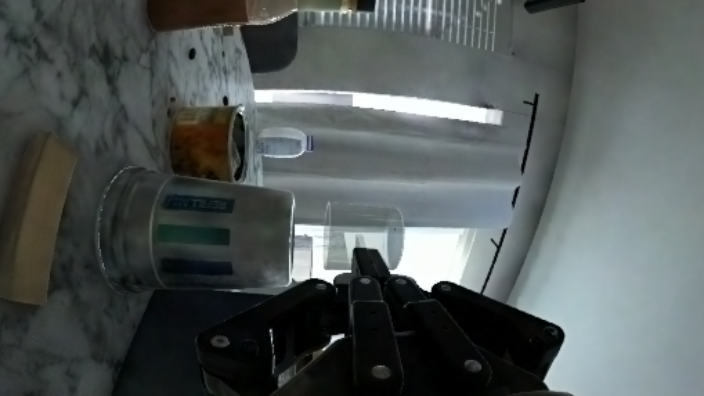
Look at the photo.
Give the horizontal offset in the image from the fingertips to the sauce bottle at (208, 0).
Roughly 10.3 cm to the left.
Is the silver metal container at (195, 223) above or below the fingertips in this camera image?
In the camera image, the silver metal container at (195, 223) is above the fingertips.
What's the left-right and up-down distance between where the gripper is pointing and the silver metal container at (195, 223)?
Needs 9.5 cm to the left and 1.9 cm up to point at the silver metal container.
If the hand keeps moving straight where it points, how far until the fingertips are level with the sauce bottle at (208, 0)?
The sauce bottle at (208, 0): 6.5 cm.
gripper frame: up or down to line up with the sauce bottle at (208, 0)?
To aim directly at the sauce bottle at (208, 0), the end effector must shift, in its own frame, up.
